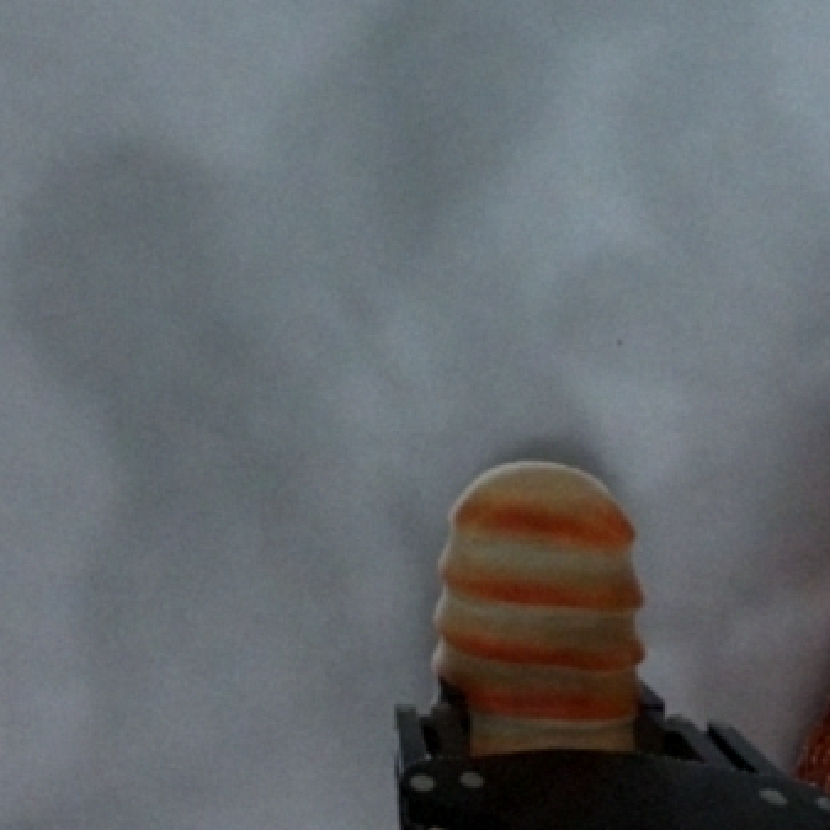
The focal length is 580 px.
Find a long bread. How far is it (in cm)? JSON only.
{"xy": [525, 577], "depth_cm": 16.4}
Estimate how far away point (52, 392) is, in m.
0.232
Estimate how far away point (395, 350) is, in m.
0.231
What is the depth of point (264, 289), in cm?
23.3
